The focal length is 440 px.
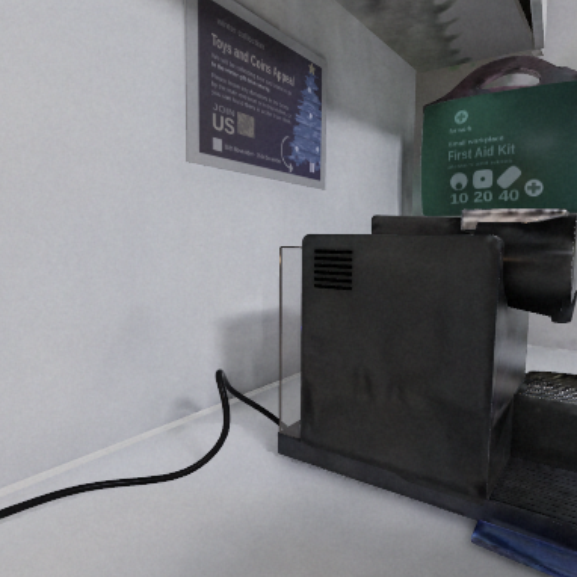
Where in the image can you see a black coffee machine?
(446, 390)

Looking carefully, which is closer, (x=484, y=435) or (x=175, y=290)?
(x=484, y=435)

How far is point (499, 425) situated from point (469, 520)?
0.272 feet

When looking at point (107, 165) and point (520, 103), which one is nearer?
point (107, 165)

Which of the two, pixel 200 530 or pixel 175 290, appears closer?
pixel 200 530

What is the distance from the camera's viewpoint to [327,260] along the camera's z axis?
0.43 meters

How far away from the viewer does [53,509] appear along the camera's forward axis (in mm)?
398

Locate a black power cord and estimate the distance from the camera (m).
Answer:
(221, 388), 0.443 m

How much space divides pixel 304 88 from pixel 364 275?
1.543 ft

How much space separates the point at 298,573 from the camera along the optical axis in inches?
12.31

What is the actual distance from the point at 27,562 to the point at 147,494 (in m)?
0.10

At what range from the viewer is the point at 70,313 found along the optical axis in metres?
0.46

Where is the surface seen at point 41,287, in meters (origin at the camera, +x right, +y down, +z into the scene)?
(-0.233, -0.001, 0.440)

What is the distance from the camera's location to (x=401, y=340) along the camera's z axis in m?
0.39

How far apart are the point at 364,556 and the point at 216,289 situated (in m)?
0.38

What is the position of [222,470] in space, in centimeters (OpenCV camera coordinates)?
(-6.5, 18.4, 45.8)

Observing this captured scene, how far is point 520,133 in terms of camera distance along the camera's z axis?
33.44 inches

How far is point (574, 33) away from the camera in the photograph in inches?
35.11

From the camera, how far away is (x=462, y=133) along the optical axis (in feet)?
3.01
